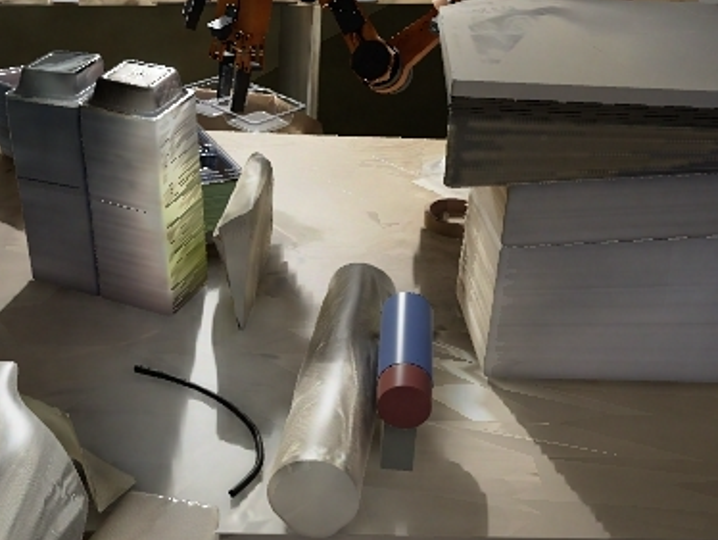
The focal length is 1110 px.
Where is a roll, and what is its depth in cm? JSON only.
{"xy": [333, 477], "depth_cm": 98.1}
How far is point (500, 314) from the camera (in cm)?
121.5
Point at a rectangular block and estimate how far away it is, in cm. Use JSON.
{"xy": [655, 62], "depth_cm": 113.8}
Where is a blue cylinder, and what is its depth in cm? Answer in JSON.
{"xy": [404, 377], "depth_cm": 104.7}
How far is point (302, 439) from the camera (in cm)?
101.3
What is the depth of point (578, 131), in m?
1.096
